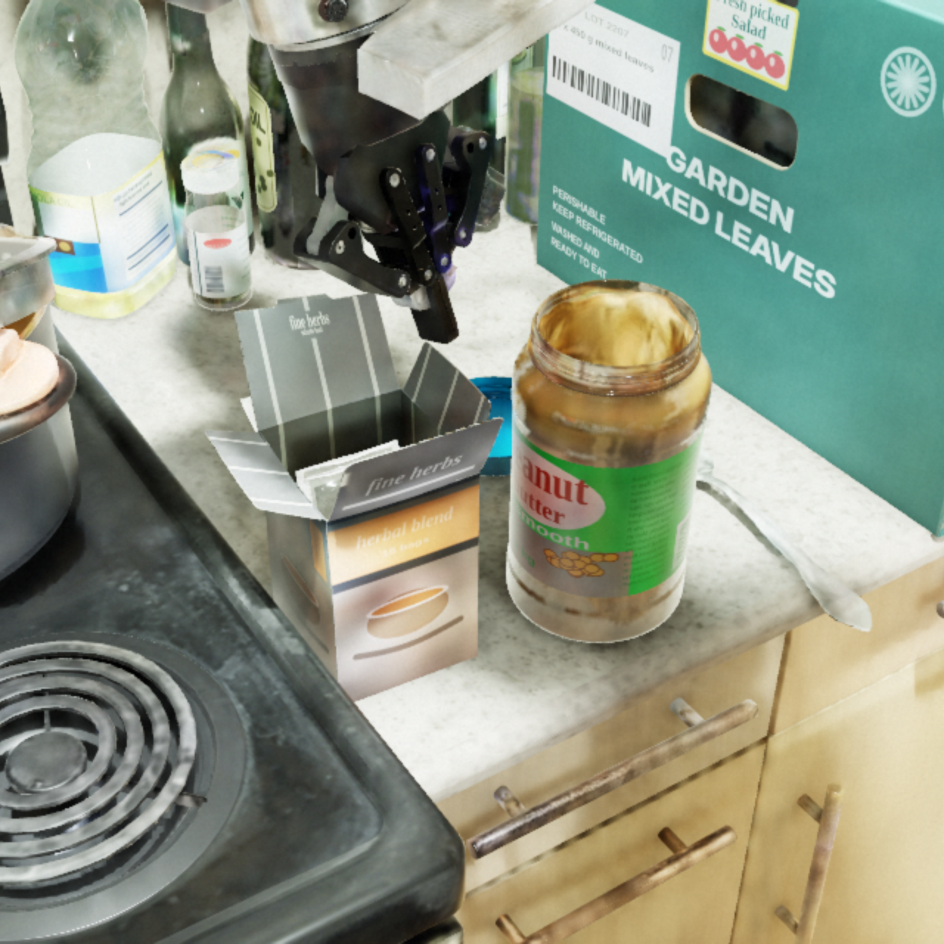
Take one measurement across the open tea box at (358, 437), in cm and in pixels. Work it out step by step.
Physical size ≈ 21.6 cm
Endpoints: (300, 296), (452, 665)
Size in pixels = √((452 - 300)² + (665 - 296)²) = 399 px
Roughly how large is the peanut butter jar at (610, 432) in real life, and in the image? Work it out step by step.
Physical size ≈ 19.9 cm
Endpoints: (604, 642), (615, 279)
Size in pixels = √((615 - 604)² + (642 - 279)²) = 363 px
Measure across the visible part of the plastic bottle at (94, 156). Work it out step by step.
Physical size ≈ 10.3 cm
Endpoints: (26, 166), (162, 148)
Size in pixels = √((162 - 26)² + (166 - 148)²) = 137 px
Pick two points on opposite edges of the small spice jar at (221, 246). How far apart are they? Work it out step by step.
Physical size ≈ 4.6 cm
Endpoints: (188, 250), (248, 244)
Size in pixels = √((248 - 188)² + (250 - 244)²) = 60 px
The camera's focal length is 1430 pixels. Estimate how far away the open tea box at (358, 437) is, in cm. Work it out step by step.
Distance from the camera = focal length · physical size / size in pixels = 1430 · 21.6 / 399 = 77.4 cm
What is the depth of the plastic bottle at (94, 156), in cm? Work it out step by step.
Distance from the camera = focal length · physical size / size in pixels = 1430 · 10.3 / 137 = 107.5 cm
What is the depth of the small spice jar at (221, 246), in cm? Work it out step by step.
Distance from the camera = focal length · physical size / size in pixels = 1430 · 4.6 / 60 = 109.6 cm
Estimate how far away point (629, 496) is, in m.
0.735
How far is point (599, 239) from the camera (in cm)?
105.7
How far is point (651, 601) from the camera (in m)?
0.788
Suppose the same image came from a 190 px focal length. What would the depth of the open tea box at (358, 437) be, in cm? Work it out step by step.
Distance from the camera = focal length · physical size / size in pixels = 190 · 21.6 / 399 = 10.3 cm
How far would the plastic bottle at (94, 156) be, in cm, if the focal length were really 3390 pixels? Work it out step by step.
Distance from the camera = focal length · physical size / size in pixels = 3390 · 10.3 / 137 = 254.9 cm
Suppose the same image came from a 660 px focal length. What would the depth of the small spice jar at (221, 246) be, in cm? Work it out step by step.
Distance from the camera = focal length · physical size / size in pixels = 660 · 4.6 / 60 = 50.6 cm
